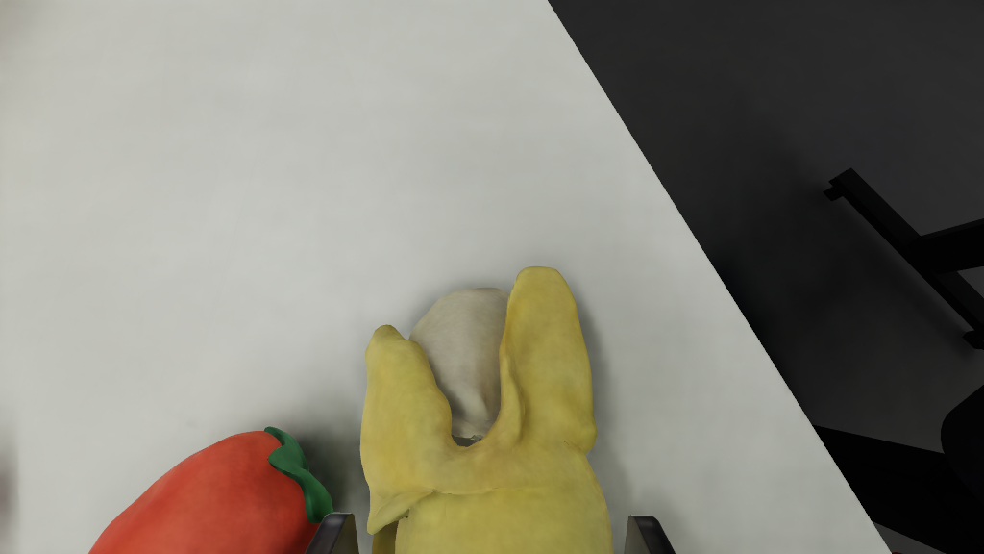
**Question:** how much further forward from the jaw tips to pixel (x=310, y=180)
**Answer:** Moving straight along its axis, the tool tip reaches the level of pixel (x=310, y=180) after 3.0in.

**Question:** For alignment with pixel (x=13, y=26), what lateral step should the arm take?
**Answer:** The left/right gap between the gripper fingers and pixel (x=13, y=26) measures 10.4in left.

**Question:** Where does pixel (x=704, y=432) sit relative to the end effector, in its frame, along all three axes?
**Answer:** The hand-frame displacement from the fingertips to pixel (x=704, y=432) is 3.2in right, 0.2in up and 1.0in forward.

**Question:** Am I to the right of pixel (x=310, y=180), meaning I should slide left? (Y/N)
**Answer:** Y

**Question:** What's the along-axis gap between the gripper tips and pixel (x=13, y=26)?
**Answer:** Looking down the gripper's axis, the fingertips are behind pixel (x=13, y=26) by 4.8in.

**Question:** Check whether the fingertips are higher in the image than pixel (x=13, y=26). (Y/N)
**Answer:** N.

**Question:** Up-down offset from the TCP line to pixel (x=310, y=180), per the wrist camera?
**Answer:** In the tool frame, the up-or-down offset from the tool line to pixel (x=310, y=180) is 4.0in up.

